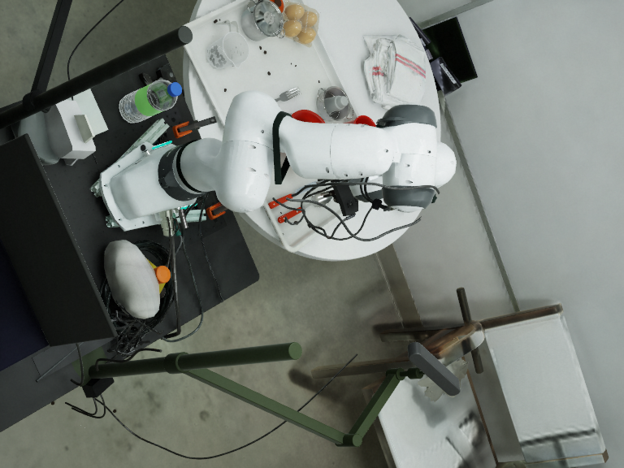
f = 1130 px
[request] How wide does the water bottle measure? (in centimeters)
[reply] 6 cm
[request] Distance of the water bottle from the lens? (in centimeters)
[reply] 244 cm
